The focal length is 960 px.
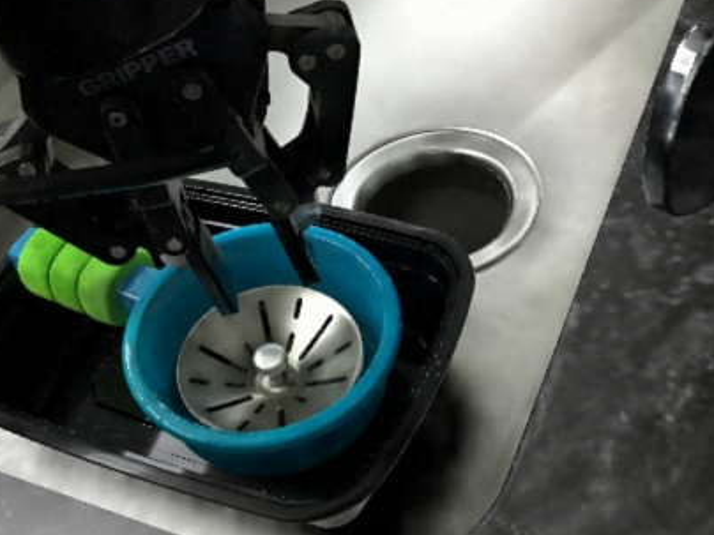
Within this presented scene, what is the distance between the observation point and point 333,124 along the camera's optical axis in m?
0.326

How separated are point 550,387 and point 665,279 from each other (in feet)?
0.161

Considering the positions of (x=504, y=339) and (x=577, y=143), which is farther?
(x=577, y=143)

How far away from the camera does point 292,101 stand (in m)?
0.594

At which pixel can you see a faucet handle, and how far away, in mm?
(676, 142), 173 mm

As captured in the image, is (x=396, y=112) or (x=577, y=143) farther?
(x=396, y=112)

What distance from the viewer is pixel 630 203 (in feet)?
0.958

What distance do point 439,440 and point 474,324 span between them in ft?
0.217

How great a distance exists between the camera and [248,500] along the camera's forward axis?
35.1cm

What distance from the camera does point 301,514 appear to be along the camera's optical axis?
0.343 metres

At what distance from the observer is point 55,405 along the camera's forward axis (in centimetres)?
46.4

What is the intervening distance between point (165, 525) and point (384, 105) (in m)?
0.284

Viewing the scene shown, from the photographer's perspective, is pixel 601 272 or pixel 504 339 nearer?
pixel 601 272

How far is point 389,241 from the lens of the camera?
433 millimetres

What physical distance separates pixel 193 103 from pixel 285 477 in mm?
180

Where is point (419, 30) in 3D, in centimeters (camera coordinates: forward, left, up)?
(61.7, -4.0, 15.2)

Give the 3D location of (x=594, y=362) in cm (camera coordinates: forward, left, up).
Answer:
(25.6, -6.4, -2.6)

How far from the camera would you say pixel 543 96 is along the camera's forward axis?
21.90 inches
